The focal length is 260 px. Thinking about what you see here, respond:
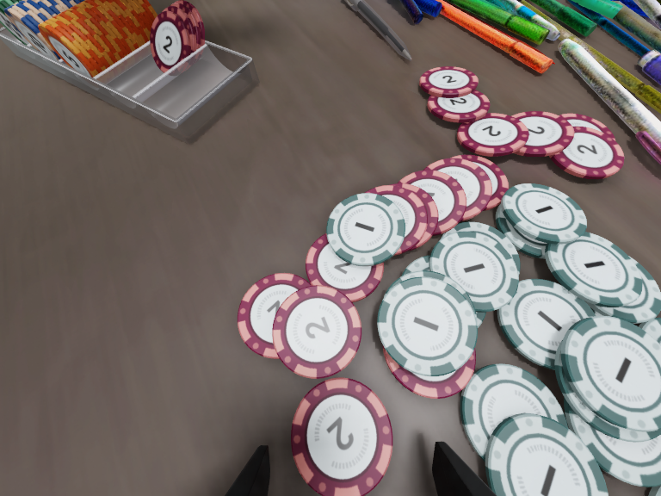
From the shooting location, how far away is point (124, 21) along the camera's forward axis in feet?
0.603

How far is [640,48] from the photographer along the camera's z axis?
0.199 metres

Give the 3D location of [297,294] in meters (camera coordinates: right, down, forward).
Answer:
(-0.015, 0.021, 0.121)

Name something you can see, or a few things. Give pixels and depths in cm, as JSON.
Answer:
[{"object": "white pen", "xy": [599, 76], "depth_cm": 17.9}, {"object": "clear plastic chip tray", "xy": [152, 96], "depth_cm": 17.8}, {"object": "white poker chip", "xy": [446, 339], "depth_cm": 10.5}]

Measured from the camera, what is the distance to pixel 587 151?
0.503 feet

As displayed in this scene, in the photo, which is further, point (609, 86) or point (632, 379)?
point (609, 86)

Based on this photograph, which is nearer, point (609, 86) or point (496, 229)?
point (496, 229)

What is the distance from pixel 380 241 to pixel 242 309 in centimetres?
7.3

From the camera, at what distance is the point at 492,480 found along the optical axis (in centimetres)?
9.2

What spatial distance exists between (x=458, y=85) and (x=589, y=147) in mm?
87

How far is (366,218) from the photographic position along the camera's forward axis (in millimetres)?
133

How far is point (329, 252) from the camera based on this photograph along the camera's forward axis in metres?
0.134

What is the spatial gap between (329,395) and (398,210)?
0.090 m

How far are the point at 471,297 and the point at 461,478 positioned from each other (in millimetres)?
66

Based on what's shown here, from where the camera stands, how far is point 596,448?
0.314 feet

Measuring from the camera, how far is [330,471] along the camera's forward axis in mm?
97

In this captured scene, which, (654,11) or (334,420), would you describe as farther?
(654,11)

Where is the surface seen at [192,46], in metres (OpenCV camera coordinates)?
(-0.100, -0.146, 0.189)
